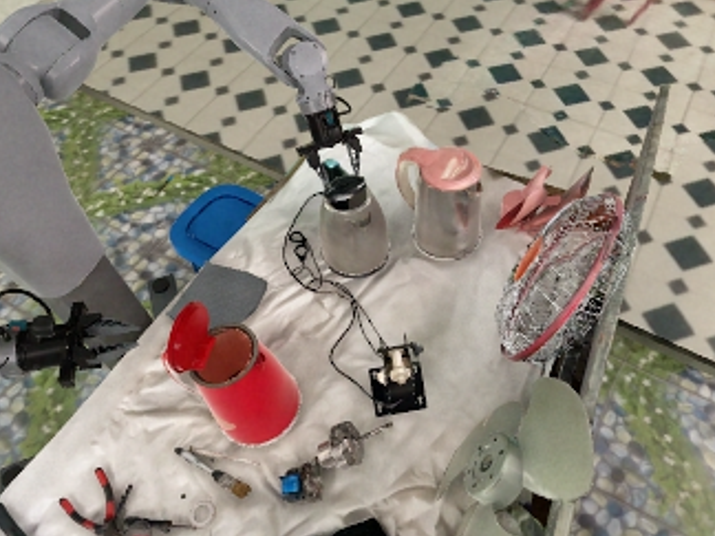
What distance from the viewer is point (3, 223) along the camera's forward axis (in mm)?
998

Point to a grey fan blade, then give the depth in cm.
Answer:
[555, 475], 86.7 cm

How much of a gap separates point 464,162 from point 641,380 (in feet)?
3.581

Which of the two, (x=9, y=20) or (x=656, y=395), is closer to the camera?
(x=9, y=20)

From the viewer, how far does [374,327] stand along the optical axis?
4.341ft

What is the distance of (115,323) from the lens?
101.0 centimetres

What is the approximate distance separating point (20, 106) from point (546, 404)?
94.7 cm

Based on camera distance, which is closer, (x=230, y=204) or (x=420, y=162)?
(x=420, y=162)

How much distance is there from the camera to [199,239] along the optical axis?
1916mm

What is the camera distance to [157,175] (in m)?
2.605

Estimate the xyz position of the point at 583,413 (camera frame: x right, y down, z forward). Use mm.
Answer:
(352, 222, 879)

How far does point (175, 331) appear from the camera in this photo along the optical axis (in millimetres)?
976

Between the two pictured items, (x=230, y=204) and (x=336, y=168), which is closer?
(x=336, y=168)

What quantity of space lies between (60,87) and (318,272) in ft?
2.133

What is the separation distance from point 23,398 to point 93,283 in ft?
3.468

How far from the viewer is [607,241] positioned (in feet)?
3.148

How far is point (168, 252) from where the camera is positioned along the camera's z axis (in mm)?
2357

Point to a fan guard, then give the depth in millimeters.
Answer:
(579,294), 954 millimeters

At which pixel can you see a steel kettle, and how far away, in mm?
(438, 217), 1298 mm

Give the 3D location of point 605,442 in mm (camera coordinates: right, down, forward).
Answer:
(774, 534, 1760)
